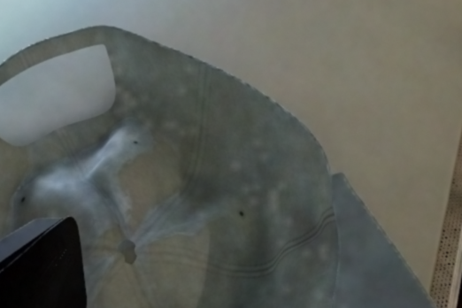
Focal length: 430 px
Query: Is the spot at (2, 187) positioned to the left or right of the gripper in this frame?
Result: left
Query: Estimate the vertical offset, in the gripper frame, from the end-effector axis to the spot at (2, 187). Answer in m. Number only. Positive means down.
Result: 0.016
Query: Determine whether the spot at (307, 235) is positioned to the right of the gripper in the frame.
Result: Yes.
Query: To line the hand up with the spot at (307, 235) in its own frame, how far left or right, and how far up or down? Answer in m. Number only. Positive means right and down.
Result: 0.012, 0.037
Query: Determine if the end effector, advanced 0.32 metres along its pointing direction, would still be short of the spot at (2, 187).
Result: No.
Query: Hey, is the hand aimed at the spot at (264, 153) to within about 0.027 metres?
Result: Yes.
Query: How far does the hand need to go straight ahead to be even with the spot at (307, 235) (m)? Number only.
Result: 0.110
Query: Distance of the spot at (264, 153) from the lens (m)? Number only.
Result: 0.247
